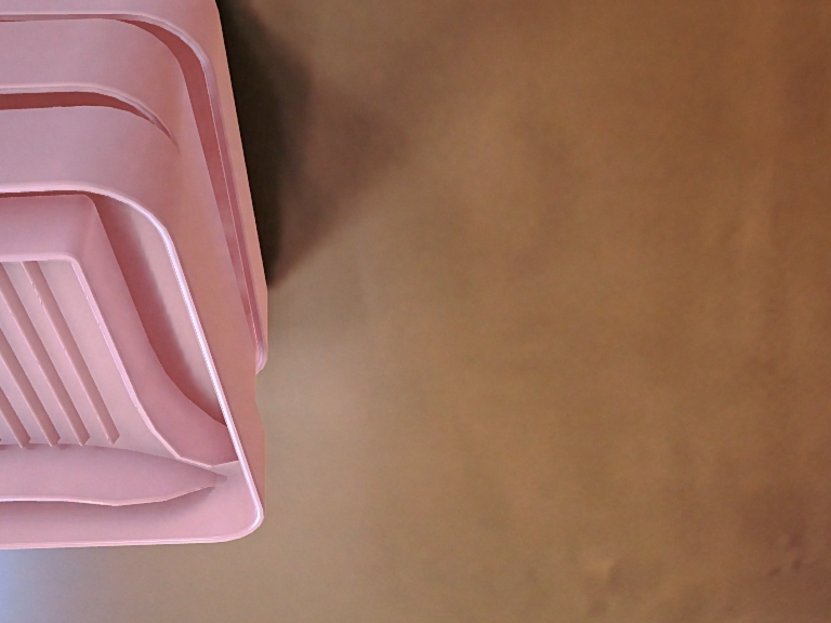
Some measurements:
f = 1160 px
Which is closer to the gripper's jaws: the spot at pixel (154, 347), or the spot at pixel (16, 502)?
spot at pixel (154, 347)
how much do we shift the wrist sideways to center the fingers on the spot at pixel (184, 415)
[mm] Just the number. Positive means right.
-35
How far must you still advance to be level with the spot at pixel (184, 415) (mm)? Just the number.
36
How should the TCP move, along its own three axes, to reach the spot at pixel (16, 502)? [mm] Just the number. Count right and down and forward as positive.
-59, 25, 42
